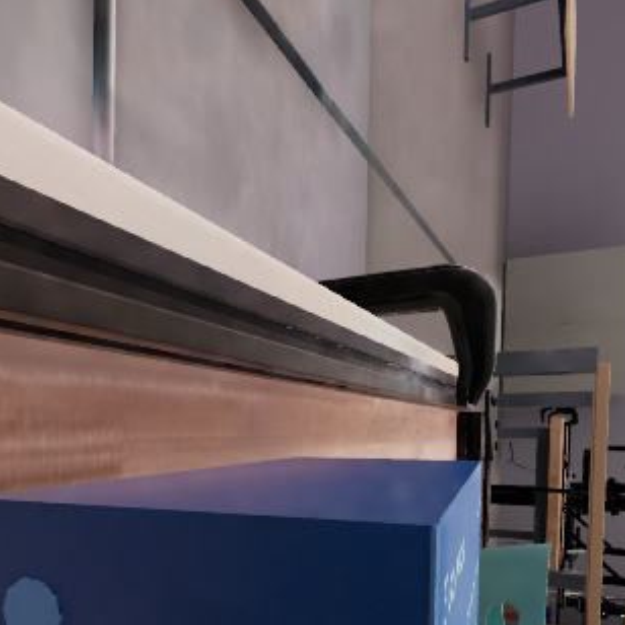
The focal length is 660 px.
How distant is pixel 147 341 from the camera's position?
131 mm

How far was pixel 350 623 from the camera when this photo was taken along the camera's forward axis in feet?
0.22

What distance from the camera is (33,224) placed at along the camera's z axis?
102mm

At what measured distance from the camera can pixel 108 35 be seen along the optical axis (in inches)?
60.83

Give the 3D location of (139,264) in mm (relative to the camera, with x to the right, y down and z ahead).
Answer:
(-34, -9, 128)

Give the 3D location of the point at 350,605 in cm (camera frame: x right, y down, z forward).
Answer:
(0.4, 3.2, 6.8)

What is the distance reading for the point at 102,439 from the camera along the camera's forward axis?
0.464 ft

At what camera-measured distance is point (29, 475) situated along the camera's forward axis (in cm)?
11.9

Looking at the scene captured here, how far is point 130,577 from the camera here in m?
0.07

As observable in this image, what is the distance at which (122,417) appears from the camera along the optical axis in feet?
0.49

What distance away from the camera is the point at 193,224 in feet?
0.62

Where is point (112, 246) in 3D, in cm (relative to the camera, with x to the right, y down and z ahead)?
(-3.7, -1.2, 12.1)
